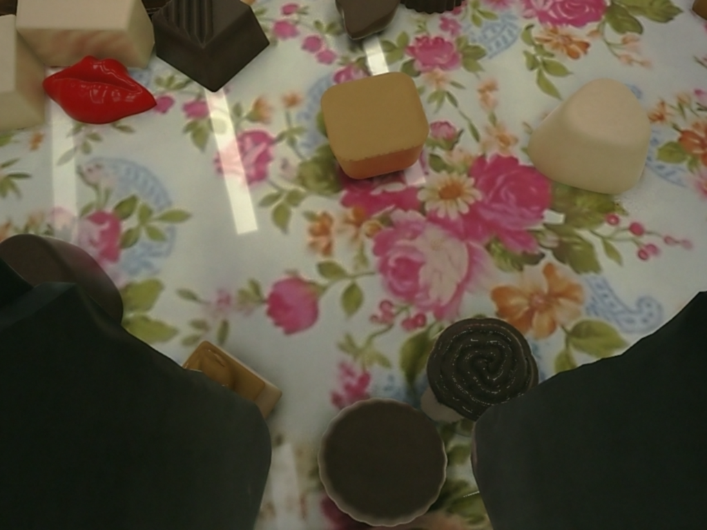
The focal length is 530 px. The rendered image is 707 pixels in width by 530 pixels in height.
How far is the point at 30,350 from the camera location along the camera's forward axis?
35 mm

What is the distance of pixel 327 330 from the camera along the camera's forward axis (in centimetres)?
13.7

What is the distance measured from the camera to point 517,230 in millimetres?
150

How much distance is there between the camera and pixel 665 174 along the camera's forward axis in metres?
0.158

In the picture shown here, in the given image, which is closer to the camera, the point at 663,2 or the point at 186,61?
the point at 186,61

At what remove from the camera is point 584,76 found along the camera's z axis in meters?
0.173

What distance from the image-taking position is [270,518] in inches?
4.69

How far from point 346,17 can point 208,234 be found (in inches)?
3.28

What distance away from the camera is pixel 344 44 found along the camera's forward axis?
178 mm

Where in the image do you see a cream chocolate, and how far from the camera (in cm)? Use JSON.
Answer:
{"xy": [601, 141], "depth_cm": 14.2}

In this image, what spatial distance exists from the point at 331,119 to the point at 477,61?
2.44 inches

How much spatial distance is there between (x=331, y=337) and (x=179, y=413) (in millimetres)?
78

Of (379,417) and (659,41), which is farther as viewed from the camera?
(659,41)

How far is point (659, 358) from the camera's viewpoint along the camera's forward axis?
46 millimetres

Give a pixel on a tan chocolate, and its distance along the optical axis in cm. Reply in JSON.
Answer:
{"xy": [380, 142], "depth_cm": 14.2}

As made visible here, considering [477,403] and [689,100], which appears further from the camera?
[689,100]

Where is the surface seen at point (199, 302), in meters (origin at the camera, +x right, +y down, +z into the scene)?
(-0.041, 0.010, 0.140)

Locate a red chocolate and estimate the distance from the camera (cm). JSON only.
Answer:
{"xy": [94, 95], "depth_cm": 15.6}

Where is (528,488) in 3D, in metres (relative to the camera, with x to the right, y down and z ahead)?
(0.025, 0.033, 0.076)

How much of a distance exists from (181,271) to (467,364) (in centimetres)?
8.0

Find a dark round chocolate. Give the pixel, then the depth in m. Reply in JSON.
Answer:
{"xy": [380, 463], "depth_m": 0.109}
